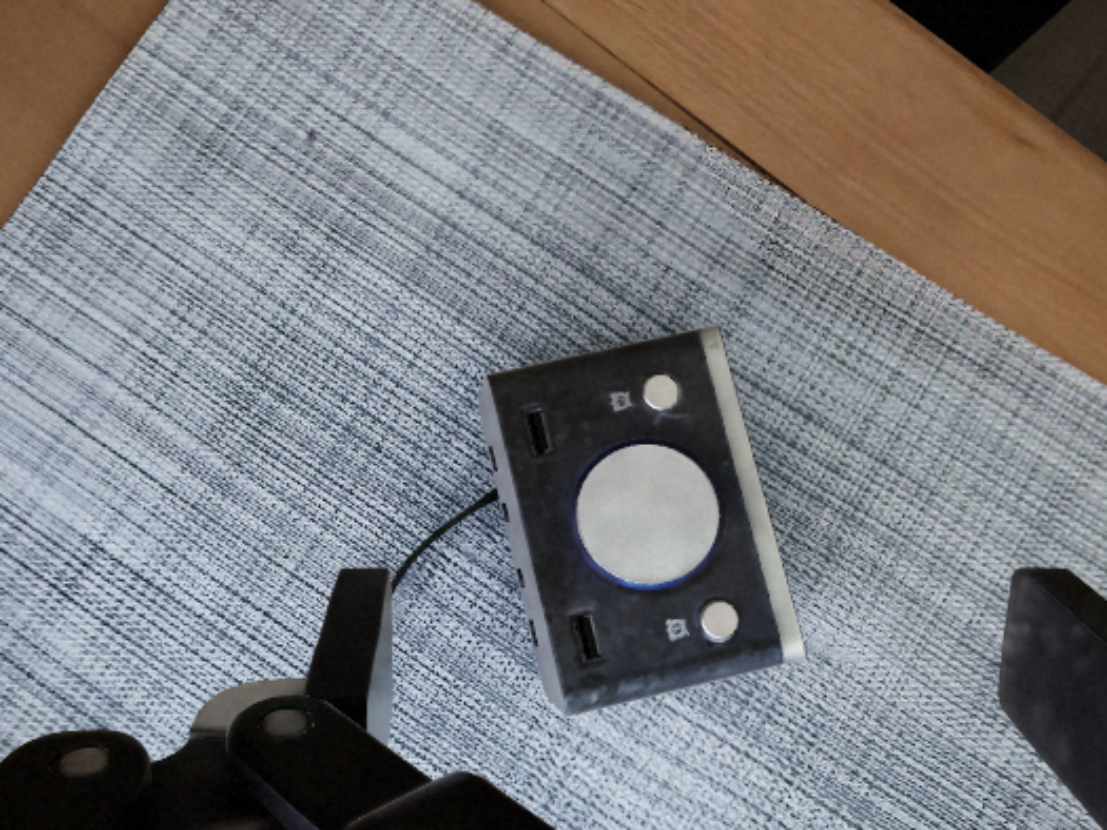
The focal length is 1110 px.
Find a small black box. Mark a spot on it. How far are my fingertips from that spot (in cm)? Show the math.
Where the fingertips would meet: at (679, 591), depth ≈ 16.8 cm
Small black box: at (642, 512), depth ≈ 30.6 cm
Ahead = object depth − fingertip depth = 30.6 − 16.8 = 13.8 cm
Right of the fingertips ≈ 1.8 cm
Down from the fingertips ≈ 0.3 cm
Distance = √(ahead² + right² + down²) = √(13.8² + 1.8² + 0.3²) = 13.9 cm
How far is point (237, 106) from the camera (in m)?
0.40
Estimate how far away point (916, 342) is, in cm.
38.6
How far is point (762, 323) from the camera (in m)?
0.39
